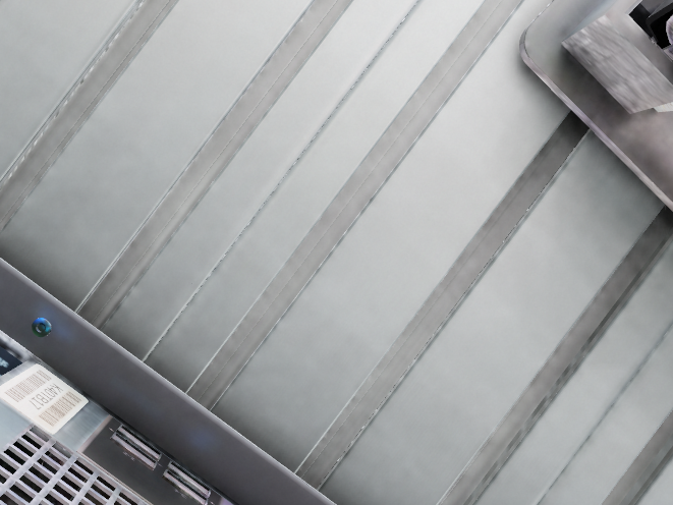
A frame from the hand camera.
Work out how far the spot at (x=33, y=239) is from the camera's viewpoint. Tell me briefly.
The depth is 27.8 centimeters.

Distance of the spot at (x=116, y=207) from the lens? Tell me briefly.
27.9 centimeters or so.

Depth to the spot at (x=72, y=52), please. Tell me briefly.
Looks like 27.6 centimeters.

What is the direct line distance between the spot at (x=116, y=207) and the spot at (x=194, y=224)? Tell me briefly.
Best guess: 2.3 centimeters.

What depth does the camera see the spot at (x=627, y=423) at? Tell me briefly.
28.8 centimeters from the camera.

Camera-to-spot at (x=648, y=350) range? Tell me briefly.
Its depth is about 28.7 centimeters.

